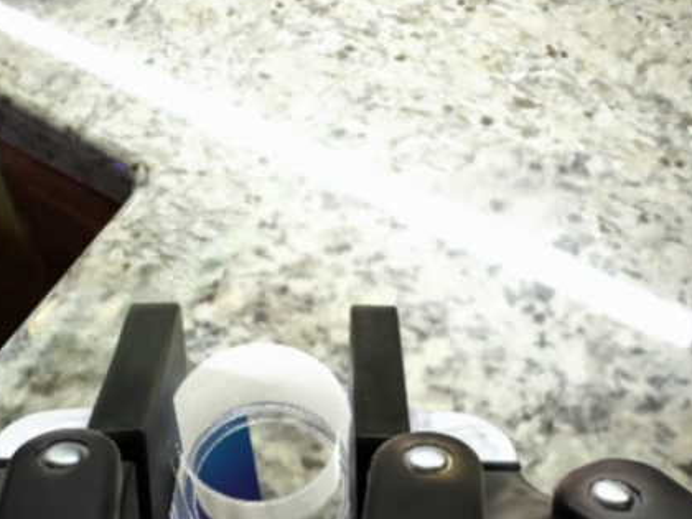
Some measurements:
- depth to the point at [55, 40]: 0.434 metres.
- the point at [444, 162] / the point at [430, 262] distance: 0.049 metres.
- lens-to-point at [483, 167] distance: 0.403 metres.
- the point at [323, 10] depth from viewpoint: 0.449 metres.
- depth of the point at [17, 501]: 0.099 metres.
